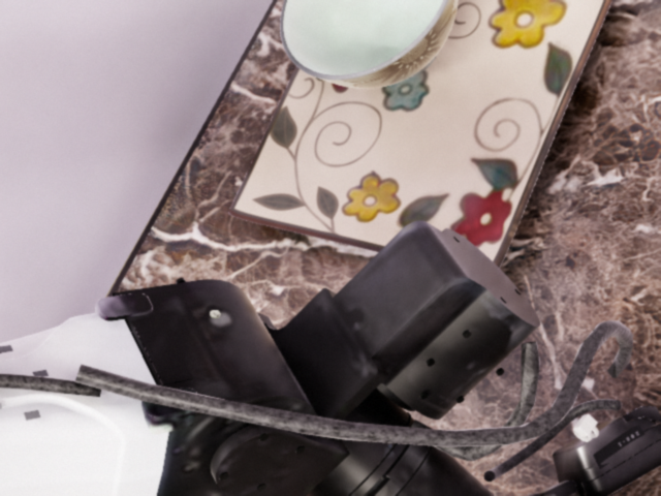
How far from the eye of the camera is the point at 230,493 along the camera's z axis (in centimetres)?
50.2

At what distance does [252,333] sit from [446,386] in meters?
0.09

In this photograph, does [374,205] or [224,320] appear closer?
[224,320]

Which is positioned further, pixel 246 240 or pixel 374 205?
pixel 246 240

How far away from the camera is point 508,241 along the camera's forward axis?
752 millimetres

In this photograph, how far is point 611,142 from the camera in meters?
0.77

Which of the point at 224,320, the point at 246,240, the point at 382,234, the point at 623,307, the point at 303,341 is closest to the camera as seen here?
the point at 224,320

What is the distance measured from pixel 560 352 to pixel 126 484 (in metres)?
0.32

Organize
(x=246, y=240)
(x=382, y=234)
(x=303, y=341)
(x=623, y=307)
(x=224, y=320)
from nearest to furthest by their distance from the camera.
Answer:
1. (x=224, y=320)
2. (x=303, y=341)
3. (x=623, y=307)
4. (x=382, y=234)
5. (x=246, y=240)

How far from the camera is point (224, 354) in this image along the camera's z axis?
0.50 meters

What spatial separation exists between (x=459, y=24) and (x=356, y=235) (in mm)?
159

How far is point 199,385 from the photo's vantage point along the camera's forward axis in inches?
18.94

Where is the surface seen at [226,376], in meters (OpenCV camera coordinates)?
(-0.038, 0.047, 0.488)

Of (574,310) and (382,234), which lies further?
(382,234)

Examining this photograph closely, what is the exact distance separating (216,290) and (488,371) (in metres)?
0.12

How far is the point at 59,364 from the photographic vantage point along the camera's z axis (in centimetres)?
47.5

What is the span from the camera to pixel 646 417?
0.61m

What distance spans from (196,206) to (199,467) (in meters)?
0.43

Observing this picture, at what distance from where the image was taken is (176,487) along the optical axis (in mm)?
495

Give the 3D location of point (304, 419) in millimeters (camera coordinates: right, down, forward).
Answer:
(-9, 60, 465)

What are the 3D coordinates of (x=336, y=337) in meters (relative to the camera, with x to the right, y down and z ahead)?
(0.002, 0.036, 0.536)

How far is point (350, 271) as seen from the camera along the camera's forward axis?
82.2 cm

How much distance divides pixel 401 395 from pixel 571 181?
275mm
